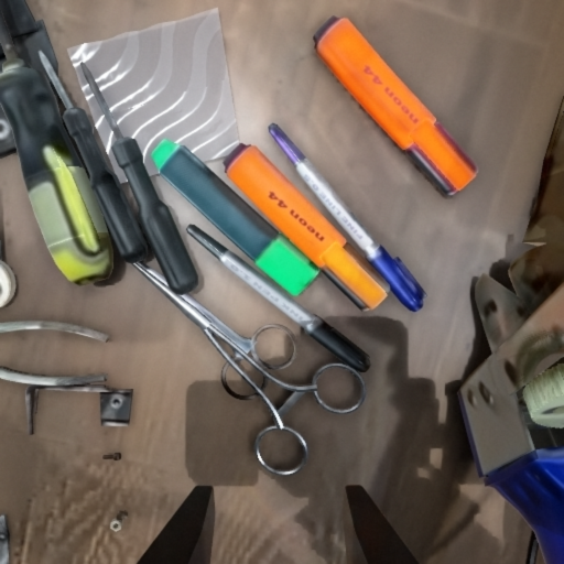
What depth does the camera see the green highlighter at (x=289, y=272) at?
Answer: 25.6 centimetres
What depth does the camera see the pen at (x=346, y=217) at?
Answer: 25.9 centimetres
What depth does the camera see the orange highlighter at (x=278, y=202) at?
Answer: 25.3 centimetres
